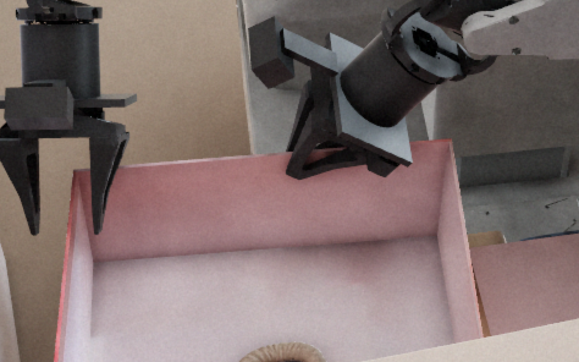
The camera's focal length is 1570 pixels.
Depth to the spot at pixel (409, 73), please. [m] A rough figure will do. -> 1.1 m, roughly.
Tell me how far into the scene the spot at pixel (494, 45) sits, measured from the camera. [m] A rough figure will do. -> Somewhere near 1.1 m.
What's the camera's distance to the spot at pixel (337, 186), in m? A rough figure will do. -> It's roughly 1.2 m from the lens.
is the camera less than 0.9 m away from the spot at pixel (433, 157) -> no
Estimate depth: the spot at pixel (5, 28). [m] A rough figure will do. -> Depth: 2.1 m.
what is distance of the spot at pixel (287, 246) to the camera
[m] A rough figure will do. -> The camera is 1.3 m from the spot at pixel (287, 246).
Estimate the distance from the camera to the spot at pixel (470, 137). [m] A rough figure will do. -> It's roughly 1.5 m from the lens.
